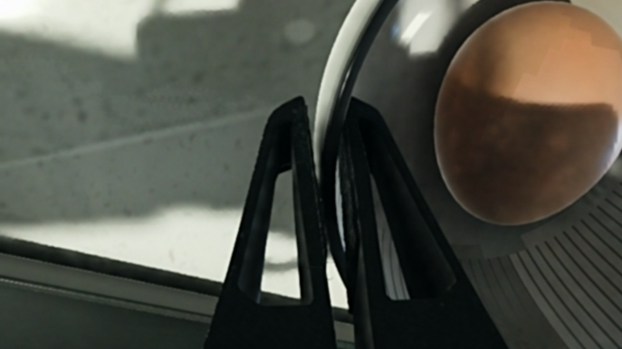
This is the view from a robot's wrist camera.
Input: Check whether the width of the brown egg at (535, 63) is under 3.2 inches. (Y/N)
Output: Y.
